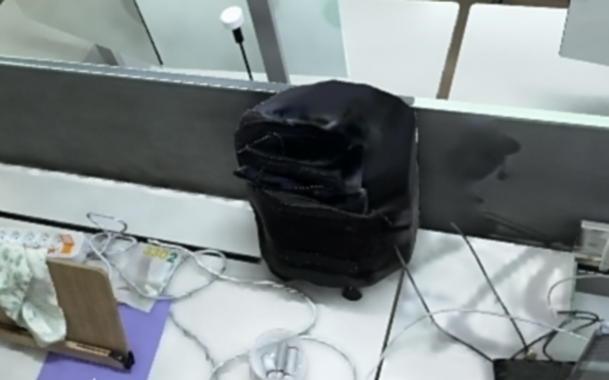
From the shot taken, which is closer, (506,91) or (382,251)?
(382,251)

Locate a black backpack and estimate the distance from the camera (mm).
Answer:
(324, 203), 1202 mm

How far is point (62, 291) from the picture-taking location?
4.503 feet

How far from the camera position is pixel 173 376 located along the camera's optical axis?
1.41 meters

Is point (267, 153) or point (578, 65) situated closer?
point (267, 153)

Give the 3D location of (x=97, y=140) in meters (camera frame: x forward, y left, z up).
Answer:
(1.667, 0.520, 0.121)

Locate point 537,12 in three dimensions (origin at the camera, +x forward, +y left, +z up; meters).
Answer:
(1.918, -0.674, 0.508)

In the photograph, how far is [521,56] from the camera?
1.82m

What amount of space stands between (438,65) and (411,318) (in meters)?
0.78

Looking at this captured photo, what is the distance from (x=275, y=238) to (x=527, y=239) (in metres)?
0.57

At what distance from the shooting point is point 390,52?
1914 mm

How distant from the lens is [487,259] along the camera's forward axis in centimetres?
146.0

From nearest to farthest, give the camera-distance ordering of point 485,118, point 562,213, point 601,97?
point 485,118 → point 562,213 → point 601,97

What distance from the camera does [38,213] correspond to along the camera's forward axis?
1.75 metres

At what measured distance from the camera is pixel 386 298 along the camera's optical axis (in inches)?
56.76

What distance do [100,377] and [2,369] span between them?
0.25m

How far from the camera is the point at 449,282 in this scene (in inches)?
56.71

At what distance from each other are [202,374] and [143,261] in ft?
1.14
